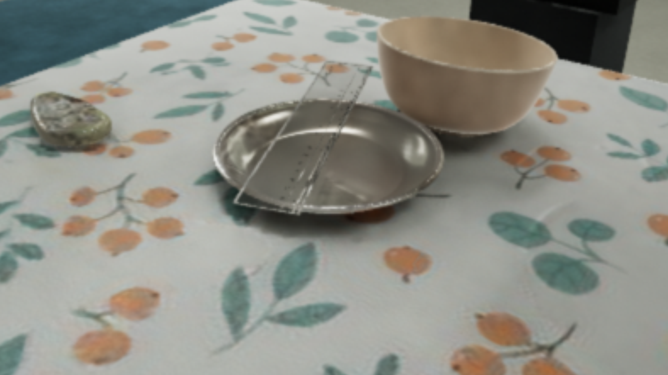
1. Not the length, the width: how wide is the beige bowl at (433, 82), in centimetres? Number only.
10.4
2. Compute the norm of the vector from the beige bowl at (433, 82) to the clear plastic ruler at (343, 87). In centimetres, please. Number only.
9.4
